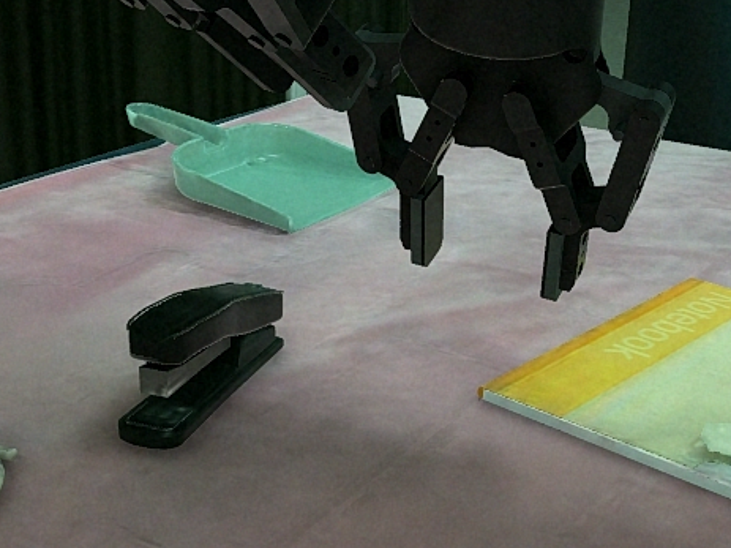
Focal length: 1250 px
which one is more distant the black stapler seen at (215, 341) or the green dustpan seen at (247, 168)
green dustpan

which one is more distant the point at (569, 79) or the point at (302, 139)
point at (302, 139)

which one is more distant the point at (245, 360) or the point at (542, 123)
point at (245, 360)

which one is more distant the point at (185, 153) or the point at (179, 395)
point at (185, 153)

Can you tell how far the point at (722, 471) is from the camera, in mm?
537

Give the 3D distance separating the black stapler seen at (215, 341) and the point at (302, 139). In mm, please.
421

